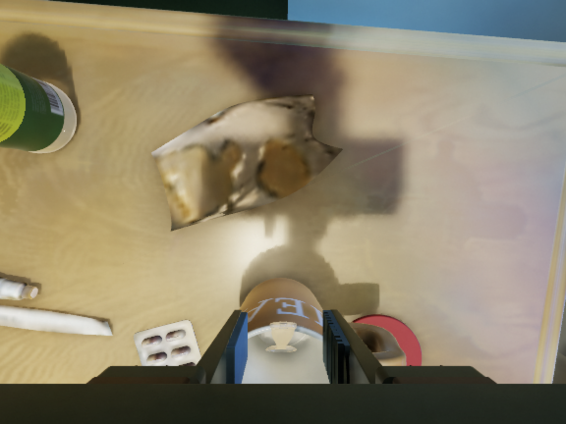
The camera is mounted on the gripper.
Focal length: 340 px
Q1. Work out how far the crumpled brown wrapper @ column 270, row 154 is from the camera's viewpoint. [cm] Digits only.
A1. 28.9

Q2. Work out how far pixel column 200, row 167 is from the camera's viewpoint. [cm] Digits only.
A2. 29.9

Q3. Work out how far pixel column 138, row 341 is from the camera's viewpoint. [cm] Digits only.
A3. 32.7

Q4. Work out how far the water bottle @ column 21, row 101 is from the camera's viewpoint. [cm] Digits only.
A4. 23.9

